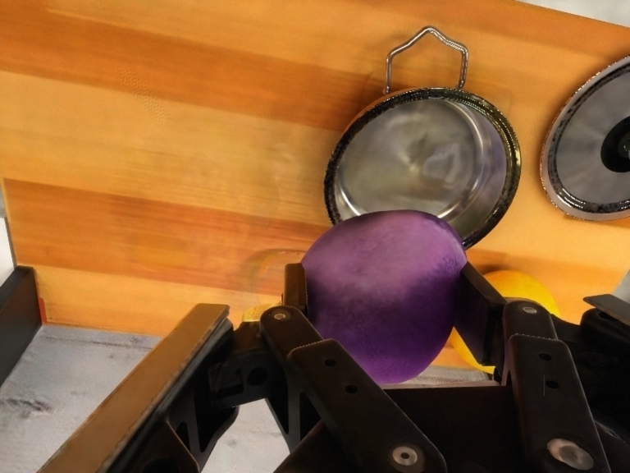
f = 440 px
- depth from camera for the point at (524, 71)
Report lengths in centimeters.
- The point at (524, 71) sits about 22.5 cm away.
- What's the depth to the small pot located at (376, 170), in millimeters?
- Around 250 mm.
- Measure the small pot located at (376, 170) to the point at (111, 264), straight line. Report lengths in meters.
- 0.176 m or so.
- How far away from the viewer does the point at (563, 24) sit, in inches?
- That's 8.4 in.
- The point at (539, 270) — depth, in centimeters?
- The point at (539, 270) sits about 29.7 cm away.
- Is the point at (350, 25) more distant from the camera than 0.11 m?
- Yes.
